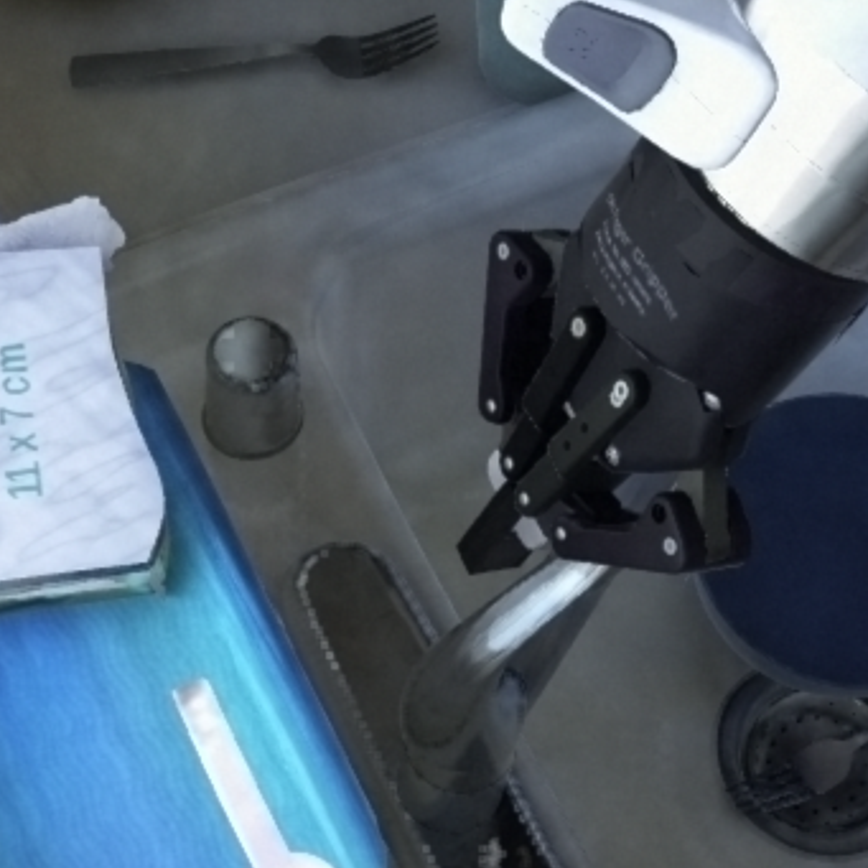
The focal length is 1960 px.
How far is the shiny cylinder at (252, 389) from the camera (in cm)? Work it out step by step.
Actual size ≈ 6.8 cm
Edges: (252, 315), (252, 460)
Size in pixels = 460 - 315 = 145 px
Distance = focal length · actual size / size in pixels = 1960 · 6.8 / 145 = 91.9 cm
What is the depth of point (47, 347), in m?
0.579
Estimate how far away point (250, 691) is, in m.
0.555
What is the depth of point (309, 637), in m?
0.836
